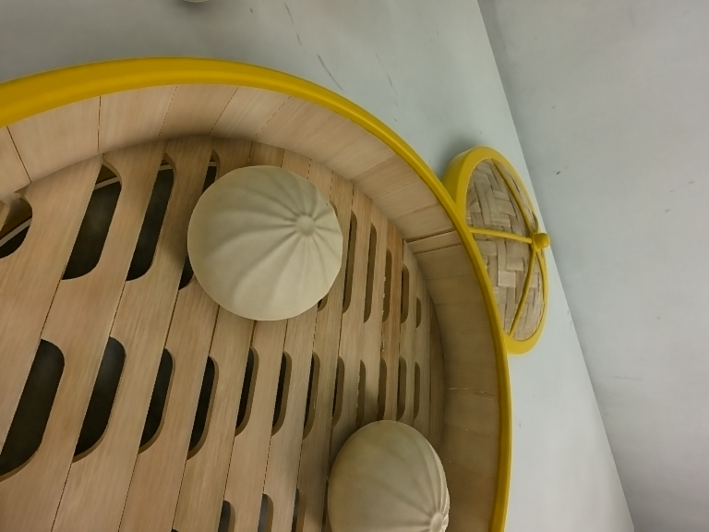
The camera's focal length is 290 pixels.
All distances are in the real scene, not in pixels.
| straight-line distance point (73, 306) to point (606, 285) | 57 cm. |
| point (437, 373) distance from viewpoint | 18 cm. |
| point (73, 306)-point (437, 126) closer to camera | Point (73, 306). |
| point (680, 122) camera depth | 33 cm. |
| viewer distance to point (61, 175) | 8 cm. |
| lens-to-point (53, 320) distance | 8 cm. |
